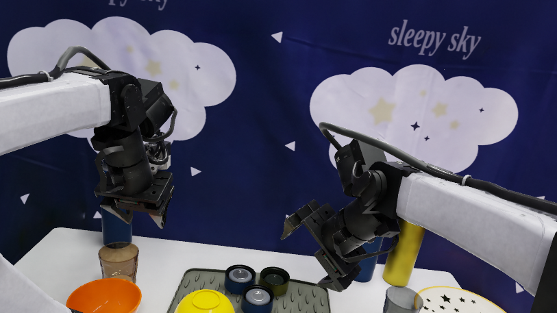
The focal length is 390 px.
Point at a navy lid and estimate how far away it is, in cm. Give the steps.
Location: (253, 294)
Endpoints: (241, 301), (273, 301)
Apparent span = 273 - 241 = 32 px
Actual span ~ 6.4 cm
Distance = focal length * actual span / apparent span = 390 * 6.4 / 32 = 78.0 cm
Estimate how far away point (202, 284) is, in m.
0.825
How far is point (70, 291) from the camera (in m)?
0.754
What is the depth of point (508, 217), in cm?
30.8
